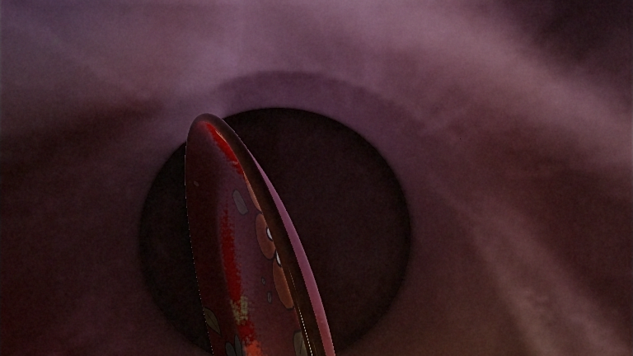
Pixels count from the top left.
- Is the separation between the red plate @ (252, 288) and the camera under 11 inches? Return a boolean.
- True
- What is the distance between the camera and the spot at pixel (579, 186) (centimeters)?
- About 8.2 centimeters.
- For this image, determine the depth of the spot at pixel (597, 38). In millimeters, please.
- About 47 millimeters.
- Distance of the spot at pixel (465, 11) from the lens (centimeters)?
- About 5.4 centimeters.
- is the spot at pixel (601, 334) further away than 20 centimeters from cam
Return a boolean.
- False
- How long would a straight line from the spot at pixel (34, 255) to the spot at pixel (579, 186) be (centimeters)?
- About 18.6 centimeters.
